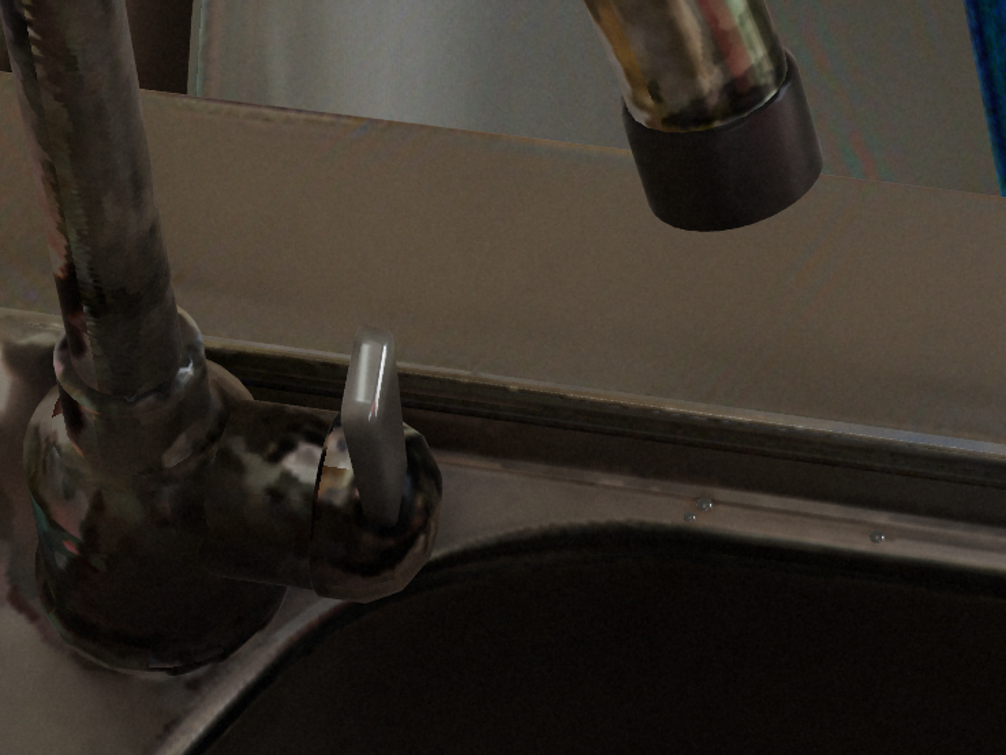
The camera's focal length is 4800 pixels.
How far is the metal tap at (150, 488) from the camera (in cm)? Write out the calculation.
Actual size ≈ 5.2 cm
Edge pixels: (24, 470), (311, 512)
Size in pixels = sqrt((311 - 24)^2 + (512 - 470)^2) = 290 px
Distance = focal length * actual size / size in pixels = 4800 * 5.2 / 290 = 86.1 cm
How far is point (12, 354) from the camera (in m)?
0.900
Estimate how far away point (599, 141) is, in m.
1.433
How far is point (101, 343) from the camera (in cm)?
80.5
